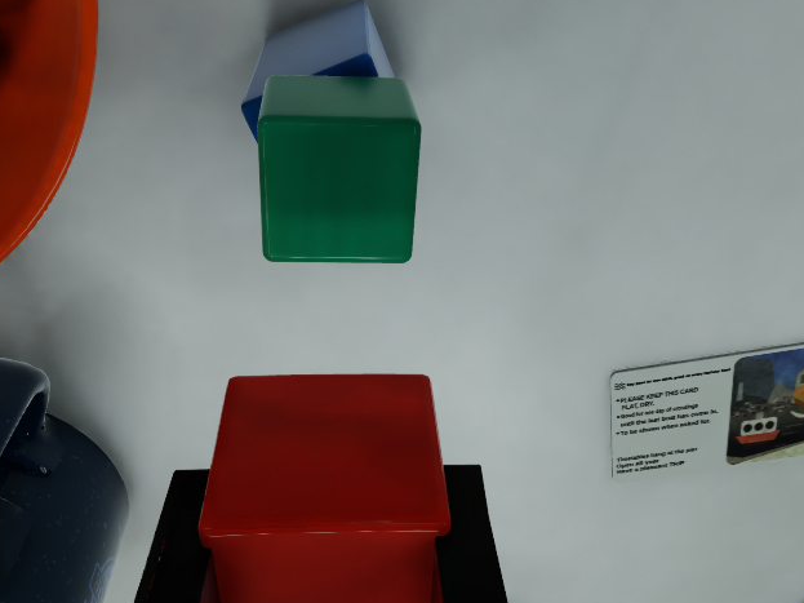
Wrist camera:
With respect to the gripper tips, the lateral displacement of the small picture card located at (x=732, y=420) is 140 millimeters to the right.
With respect to the gripper tips, the lateral displacement of the green cube located at (x=319, y=190) is 3 millimeters to the left.
The fingertips would come level with the green cube located at (x=319, y=190) after a forward move of 57 millimeters.
